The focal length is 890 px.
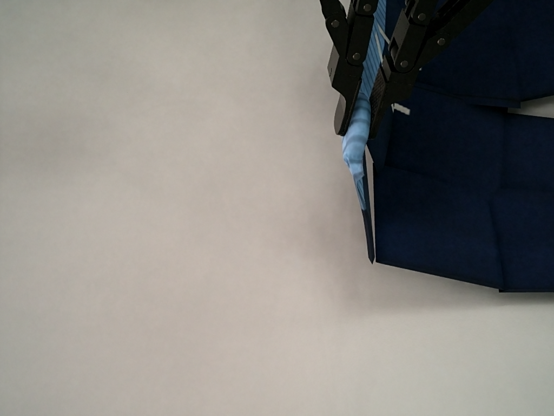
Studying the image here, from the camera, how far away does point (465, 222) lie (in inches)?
23.10

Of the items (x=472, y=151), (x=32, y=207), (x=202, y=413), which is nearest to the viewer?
(x=202, y=413)

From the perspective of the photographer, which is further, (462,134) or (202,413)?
(462,134)

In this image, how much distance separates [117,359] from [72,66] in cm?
25.6

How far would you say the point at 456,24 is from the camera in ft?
1.496

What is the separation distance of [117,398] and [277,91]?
0.258m

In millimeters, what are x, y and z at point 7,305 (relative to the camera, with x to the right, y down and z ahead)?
(-190, 68, 627)

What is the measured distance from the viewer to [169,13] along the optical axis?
2.405ft

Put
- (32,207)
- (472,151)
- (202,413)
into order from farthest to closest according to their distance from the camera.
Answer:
(32,207) > (472,151) > (202,413)

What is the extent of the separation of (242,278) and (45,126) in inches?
8.25

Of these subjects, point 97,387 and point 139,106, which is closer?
point 97,387

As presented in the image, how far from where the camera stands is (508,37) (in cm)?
67.1

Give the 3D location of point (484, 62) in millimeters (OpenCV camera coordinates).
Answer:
(153, -107, 657)

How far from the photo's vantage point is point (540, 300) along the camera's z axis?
579 millimetres

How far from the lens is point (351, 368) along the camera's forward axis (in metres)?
0.574

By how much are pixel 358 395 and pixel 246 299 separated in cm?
10.0

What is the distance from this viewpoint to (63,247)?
64.3 cm

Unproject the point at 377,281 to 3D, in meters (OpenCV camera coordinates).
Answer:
(0.068, 0.049, 0.600)

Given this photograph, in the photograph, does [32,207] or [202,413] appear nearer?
[202,413]

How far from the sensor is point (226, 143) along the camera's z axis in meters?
0.667

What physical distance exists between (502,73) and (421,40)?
0.692ft

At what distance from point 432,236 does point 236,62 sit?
22.7 centimetres

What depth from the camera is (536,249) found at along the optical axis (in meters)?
0.582
